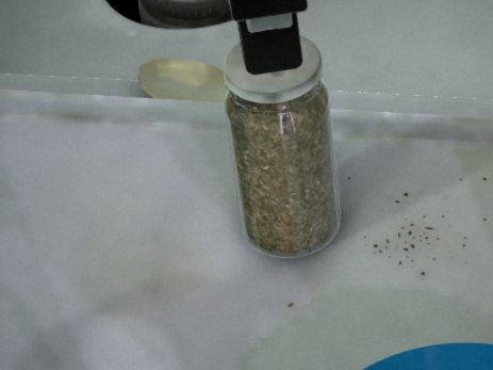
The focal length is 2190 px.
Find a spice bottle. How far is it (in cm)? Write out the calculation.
Location: (307, 211)
Edge pixels: (234, 174), (335, 161)
Size in pixels = √((335 - 234)² + (174 - 161)²) = 102 px
Real size ≈ 4.2 cm
Distance = focal length · real size / size in pixels = 2190 · 4.2 / 102 = 90.2 cm
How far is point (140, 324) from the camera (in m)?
0.895
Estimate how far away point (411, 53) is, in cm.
112.1
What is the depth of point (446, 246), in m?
0.916
